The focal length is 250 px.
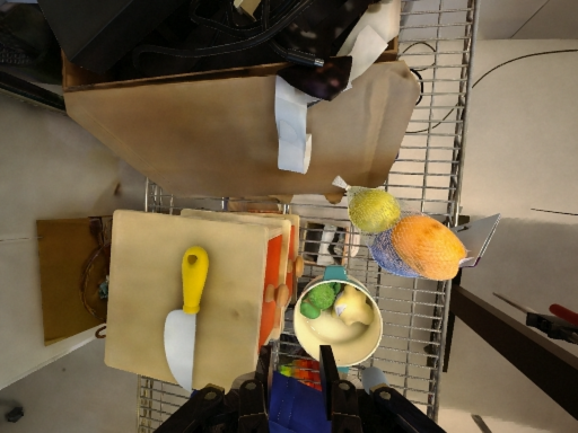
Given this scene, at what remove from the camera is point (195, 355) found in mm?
218

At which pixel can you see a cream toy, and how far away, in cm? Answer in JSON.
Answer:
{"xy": [349, 310], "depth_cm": 37.9}

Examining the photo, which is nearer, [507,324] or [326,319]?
[326,319]

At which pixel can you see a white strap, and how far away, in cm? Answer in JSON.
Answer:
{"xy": [299, 146], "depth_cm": 23.2}

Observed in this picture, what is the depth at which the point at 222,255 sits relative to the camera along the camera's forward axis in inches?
8.26

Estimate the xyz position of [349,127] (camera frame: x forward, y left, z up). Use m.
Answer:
(0.261, -0.063, 0.093)

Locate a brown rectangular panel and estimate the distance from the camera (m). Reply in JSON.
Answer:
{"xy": [61, 280], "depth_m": 0.887}

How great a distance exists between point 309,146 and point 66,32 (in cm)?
23.2

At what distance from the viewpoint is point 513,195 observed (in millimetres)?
973

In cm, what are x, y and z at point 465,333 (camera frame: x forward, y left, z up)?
(102.2, -72.5, -47.9)

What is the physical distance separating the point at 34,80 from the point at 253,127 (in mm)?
652

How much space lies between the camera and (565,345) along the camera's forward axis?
95.5cm

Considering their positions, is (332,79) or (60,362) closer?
(332,79)

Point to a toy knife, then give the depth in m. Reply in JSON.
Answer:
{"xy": [198, 272], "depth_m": 0.203}

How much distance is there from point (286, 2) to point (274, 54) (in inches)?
3.22

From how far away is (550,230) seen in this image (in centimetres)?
95.2

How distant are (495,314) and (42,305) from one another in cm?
140.8

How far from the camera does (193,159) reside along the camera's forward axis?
337mm

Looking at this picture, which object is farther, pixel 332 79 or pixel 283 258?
pixel 283 258

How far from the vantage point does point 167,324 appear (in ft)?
0.706

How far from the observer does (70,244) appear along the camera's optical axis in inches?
35.45
